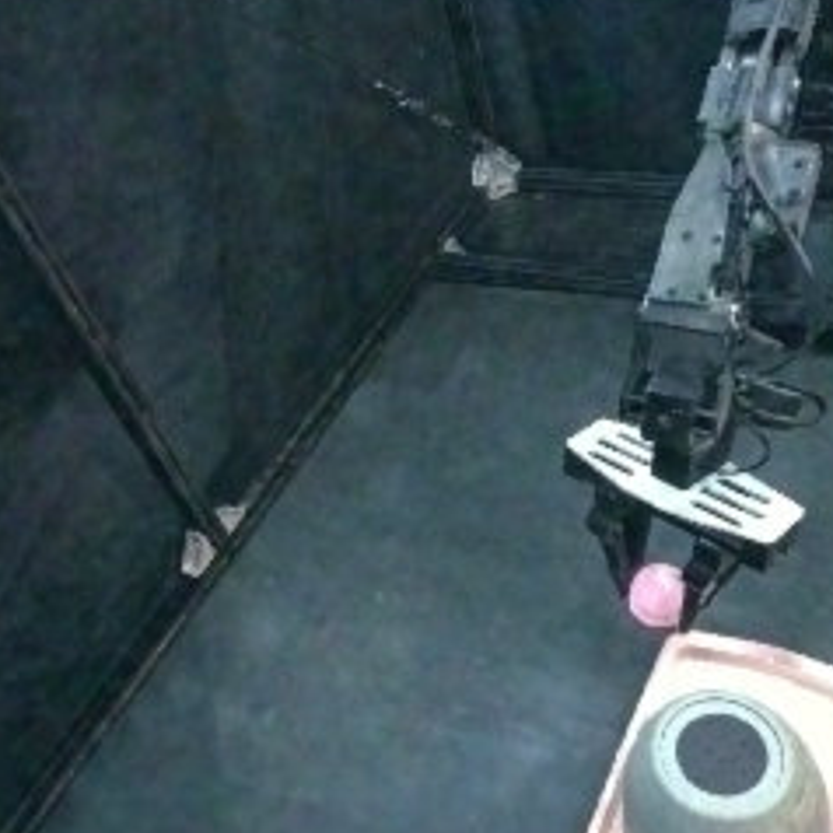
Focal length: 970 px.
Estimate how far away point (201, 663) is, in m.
0.80
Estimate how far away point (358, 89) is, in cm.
96.3
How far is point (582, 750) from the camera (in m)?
0.67
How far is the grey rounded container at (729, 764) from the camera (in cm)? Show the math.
True size ≈ 10.9 cm
Edges: (623, 815), (828, 815)
Size in pixels = 828 - 623 = 205 px
Distance = focal length × true size / size in pixels = 970 × 10.9 / 205 = 51.6 cm
